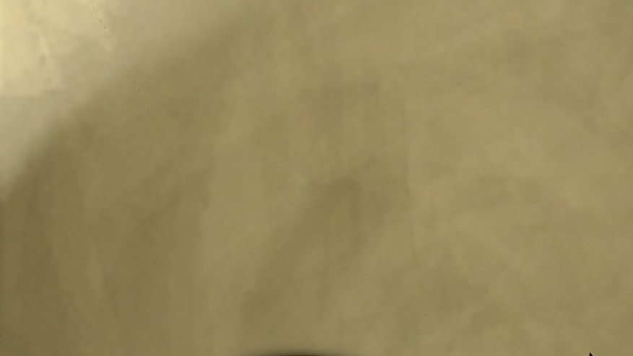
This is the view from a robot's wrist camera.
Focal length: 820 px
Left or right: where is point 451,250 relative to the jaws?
right
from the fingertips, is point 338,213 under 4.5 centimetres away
Yes
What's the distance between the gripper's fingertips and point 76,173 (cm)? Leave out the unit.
3.0
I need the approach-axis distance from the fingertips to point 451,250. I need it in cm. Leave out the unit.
0.8
